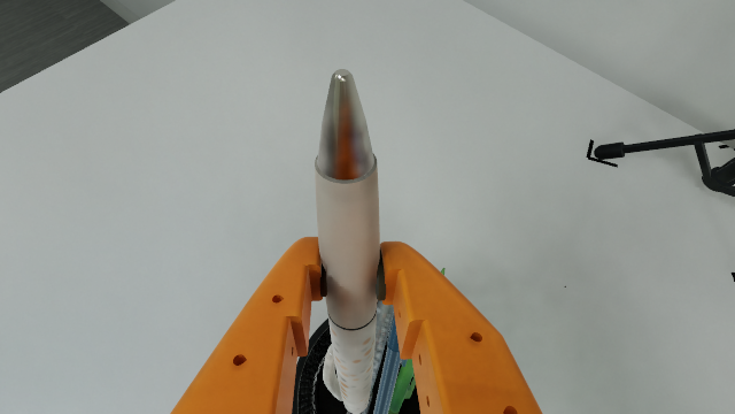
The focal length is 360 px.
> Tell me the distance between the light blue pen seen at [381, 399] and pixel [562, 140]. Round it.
roughly 32 cm
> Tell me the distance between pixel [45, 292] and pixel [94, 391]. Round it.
roughly 9 cm
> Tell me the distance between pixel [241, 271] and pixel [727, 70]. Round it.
roughly 49 cm
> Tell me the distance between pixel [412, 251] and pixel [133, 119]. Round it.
roughly 39 cm
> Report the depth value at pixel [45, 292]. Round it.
About 28 cm.
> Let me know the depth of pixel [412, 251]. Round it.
That's 7 cm.
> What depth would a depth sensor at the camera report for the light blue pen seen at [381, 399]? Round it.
It's roughly 21 cm from the lens.
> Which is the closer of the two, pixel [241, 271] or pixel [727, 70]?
Pixel [241, 271], it seems.
